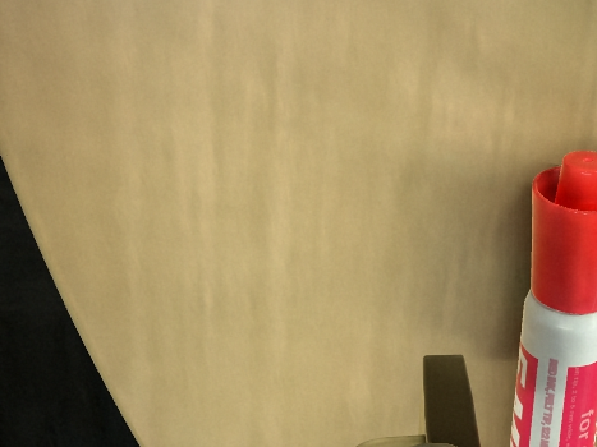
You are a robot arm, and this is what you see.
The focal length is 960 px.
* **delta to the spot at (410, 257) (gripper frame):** Left by 2.4 cm, up by 1.9 cm, forward by 2.6 cm
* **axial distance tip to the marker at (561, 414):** 1.4 cm
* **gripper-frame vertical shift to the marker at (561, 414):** Down by 0.9 cm
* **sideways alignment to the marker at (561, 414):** Right by 0.5 cm
